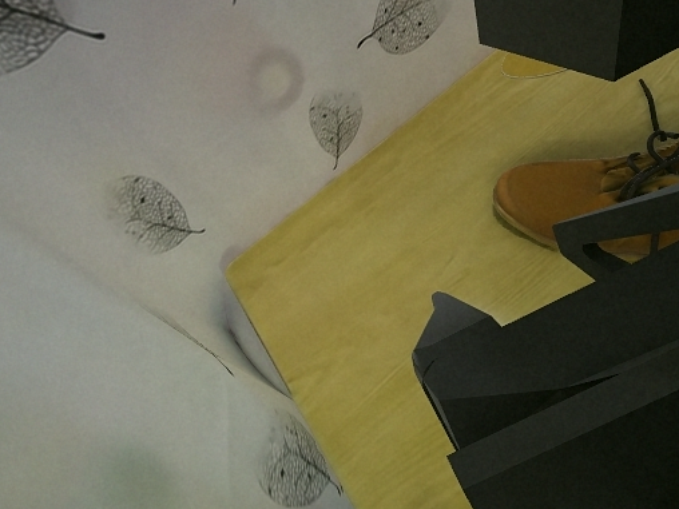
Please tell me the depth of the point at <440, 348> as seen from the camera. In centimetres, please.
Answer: 7.9 centimeters
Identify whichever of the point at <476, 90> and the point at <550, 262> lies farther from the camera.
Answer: the point at <476, 90>
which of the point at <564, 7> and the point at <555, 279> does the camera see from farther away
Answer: the point at <555, 279>
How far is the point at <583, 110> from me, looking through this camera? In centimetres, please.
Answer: 47.9 centimeters
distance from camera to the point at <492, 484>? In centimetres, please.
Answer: 5.1 centimeters
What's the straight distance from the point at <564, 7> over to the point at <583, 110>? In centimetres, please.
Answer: 55.0 centimeters
